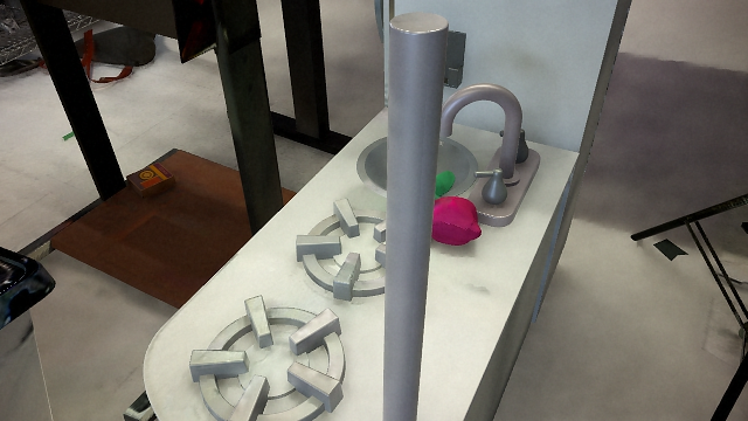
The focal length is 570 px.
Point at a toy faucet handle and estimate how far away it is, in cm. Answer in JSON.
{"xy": [492, 194], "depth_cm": 66.8}
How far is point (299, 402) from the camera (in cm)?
49.9
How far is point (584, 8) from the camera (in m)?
0.677
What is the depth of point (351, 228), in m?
0.646
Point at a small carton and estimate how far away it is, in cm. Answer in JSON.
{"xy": [157, 179], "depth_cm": 138.0}
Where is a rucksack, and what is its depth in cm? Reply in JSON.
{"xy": [120, 40], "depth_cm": 208.2}
